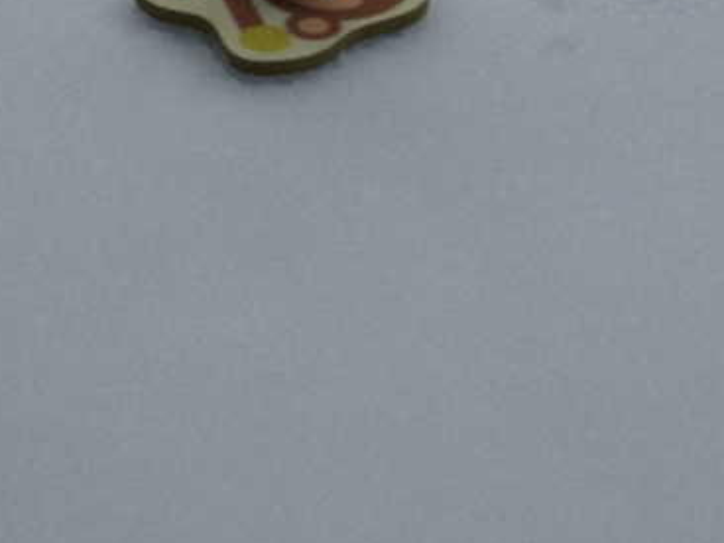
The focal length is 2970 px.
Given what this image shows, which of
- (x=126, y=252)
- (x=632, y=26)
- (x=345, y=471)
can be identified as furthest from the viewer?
(x=632, y=26)

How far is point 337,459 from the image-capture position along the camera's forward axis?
1.110 ft

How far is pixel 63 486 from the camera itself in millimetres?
335

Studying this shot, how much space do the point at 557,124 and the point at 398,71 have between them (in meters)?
0.025

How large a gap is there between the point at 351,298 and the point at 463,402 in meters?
0.025

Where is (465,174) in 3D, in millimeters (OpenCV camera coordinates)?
(13, -13, 386)

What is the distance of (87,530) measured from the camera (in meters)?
0.329

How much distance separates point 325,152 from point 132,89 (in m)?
0.031

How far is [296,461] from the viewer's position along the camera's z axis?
13.32 inches

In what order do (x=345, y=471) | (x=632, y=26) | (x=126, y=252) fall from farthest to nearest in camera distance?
(x=632, y=26) > (x=126, y=252) > (x=345, y=471)

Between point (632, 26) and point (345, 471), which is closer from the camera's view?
point (345, 471)

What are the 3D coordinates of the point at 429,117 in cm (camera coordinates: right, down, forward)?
(0.9, -2.1, 39.8)

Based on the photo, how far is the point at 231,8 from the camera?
415mm

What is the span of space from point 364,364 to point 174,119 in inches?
2.37

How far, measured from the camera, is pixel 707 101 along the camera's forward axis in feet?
1.313

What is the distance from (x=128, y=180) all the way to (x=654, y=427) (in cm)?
8.3

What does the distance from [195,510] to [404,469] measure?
0.024 m

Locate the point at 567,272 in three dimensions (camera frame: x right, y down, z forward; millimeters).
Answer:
(26, 0, 368)

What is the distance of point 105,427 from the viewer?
0.344 meters

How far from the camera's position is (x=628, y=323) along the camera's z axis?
1.179ft

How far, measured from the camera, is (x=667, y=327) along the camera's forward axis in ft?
1.176

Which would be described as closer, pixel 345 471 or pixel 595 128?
pixel 345 471

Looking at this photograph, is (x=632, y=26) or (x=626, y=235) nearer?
(x=626, y=235)
